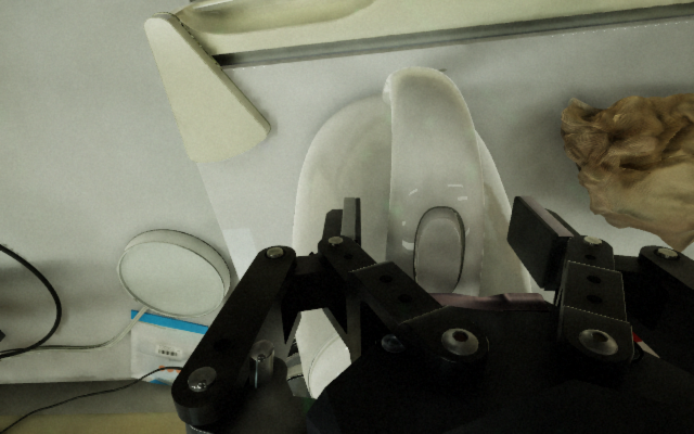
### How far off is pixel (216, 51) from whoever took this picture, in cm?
29.7 centimeters

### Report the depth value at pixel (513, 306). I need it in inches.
3.9 inches

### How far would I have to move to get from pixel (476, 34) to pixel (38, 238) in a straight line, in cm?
64.6 centimeters

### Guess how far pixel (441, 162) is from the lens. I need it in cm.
13.4 centimeters

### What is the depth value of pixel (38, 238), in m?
0.583 meters

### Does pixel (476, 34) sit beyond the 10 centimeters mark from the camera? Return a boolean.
true

